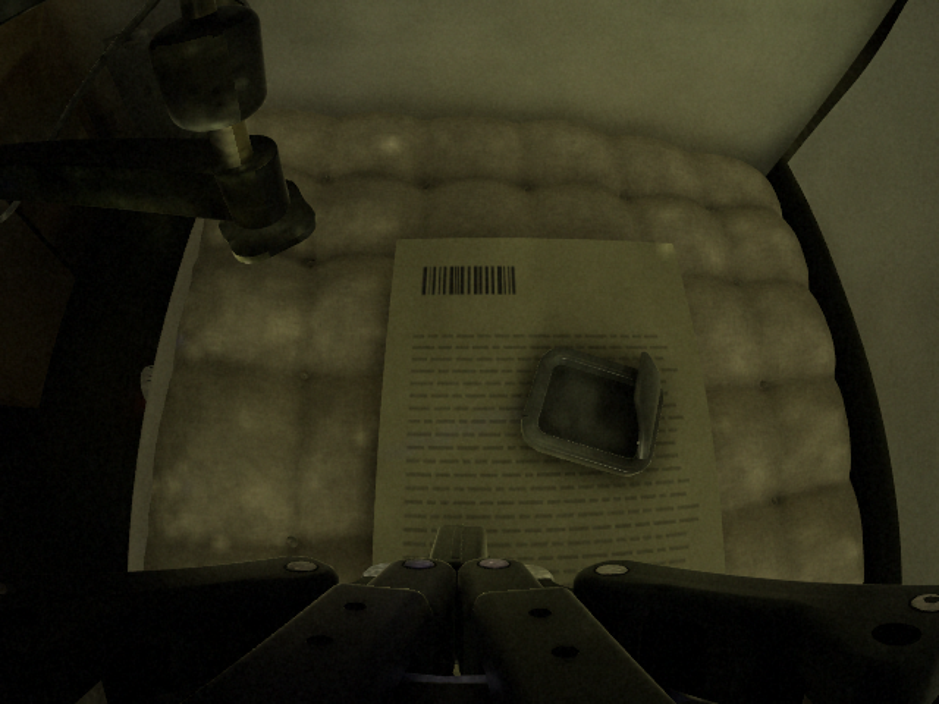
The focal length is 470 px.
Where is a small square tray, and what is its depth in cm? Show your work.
Pixel: (596, 392)
Opposite edges: (529, 393), (660, 419)
Size in the image = sqrt((660 - 529)**2 + (419 - 393)**2) = 134 px
Physical size ~ 5.2 cm
Distance = focal length * physical size / size in the image = 470 * 5.2 / 134 = 18.2 cm
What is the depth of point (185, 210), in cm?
15.4
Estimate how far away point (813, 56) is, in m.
0.23
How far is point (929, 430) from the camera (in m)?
0.18
